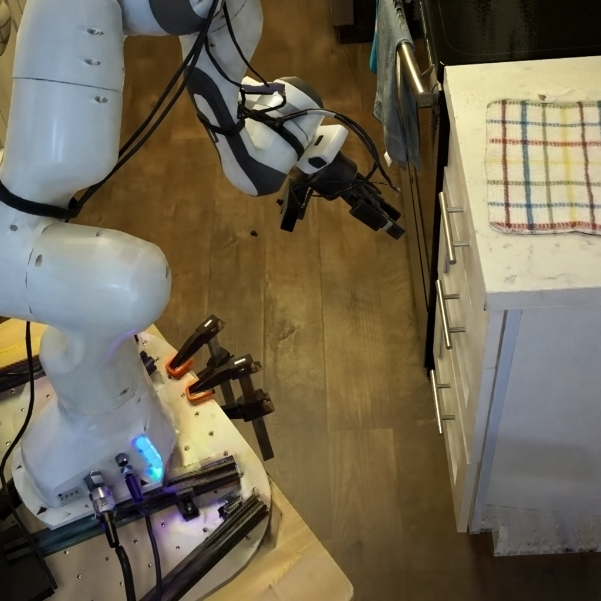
closest to lens, the gray towel at [391, 31] or the spot at pixel [315, 360]: the gray towel at [391, 31]
further back: the spot at pixel [307, 132] or the spot at pixel [426, 251]: the spot at pixel [426, 251]
the spot at pixel [388, 304] z-depth: 2.32 metres
the spot at pixel [598, 588] z distance from camera: 1.81 metres
